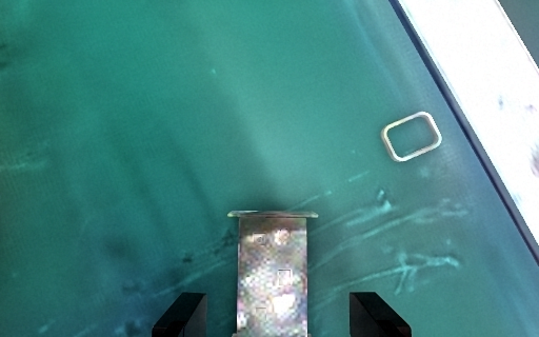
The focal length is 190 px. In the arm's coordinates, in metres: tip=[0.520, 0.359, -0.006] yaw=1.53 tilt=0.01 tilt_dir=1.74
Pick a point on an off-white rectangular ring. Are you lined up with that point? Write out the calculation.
Off-white rectangular ring: pixel (386, 140)
Spot straight below the gripper: (275, 276)
Error right in the image: about 0.062 m
Error up in the image: about 0.070 m
Image right, in the arm's axes = (cos(yaw), sin(yaw)) = (cos(1.53), sin(1.53)) = (0.041, 0.999)
Image up, in the arm's axes = (-sin(yaw), cos(yaw)) = (-0.999, 0.041)
Move = error right * image right + error up * image up = 0.062 * (0.041, 0.999) + 0.070 * (-0.999, 0.041) = (-0.067, 0.065) m
Target = tip + move = (0.520, 0.359) + (-0.067, 0.065) = (0.453, 0.424) m
Length of the move = sqrt((-0.067)^2 + 0.065^2) = 0.093 m
Lined up (within 0.02 m)? 0.093 >= 0.02, so no
